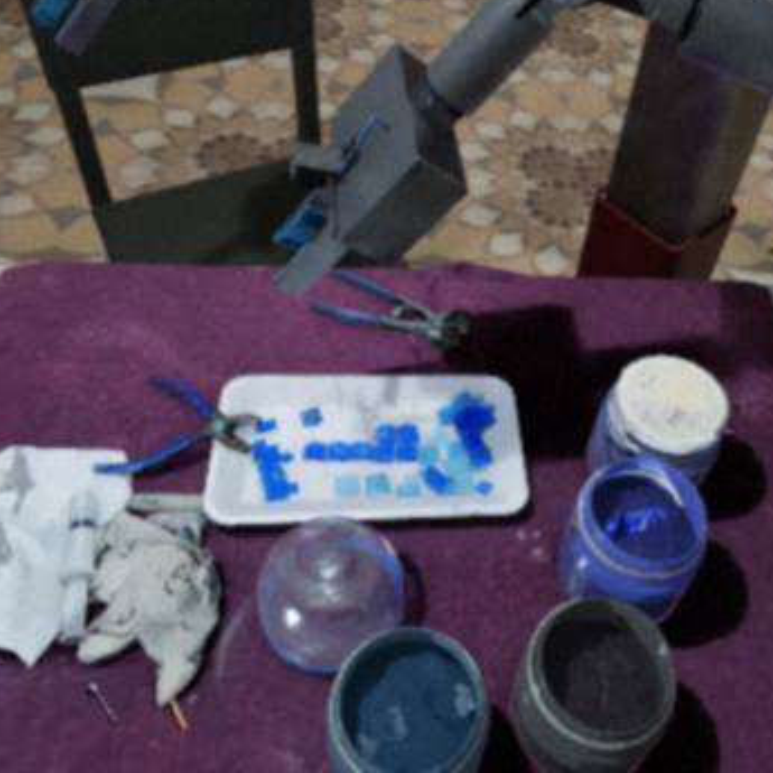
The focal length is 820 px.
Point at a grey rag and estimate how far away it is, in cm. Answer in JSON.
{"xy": [162, 559], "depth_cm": 65.0}
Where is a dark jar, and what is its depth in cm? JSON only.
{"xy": [624, 695], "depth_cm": 59.4}
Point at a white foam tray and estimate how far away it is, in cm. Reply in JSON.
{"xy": [341, 422], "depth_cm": 79.2}
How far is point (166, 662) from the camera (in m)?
0.618
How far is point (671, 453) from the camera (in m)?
0.692
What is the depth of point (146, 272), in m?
0.901
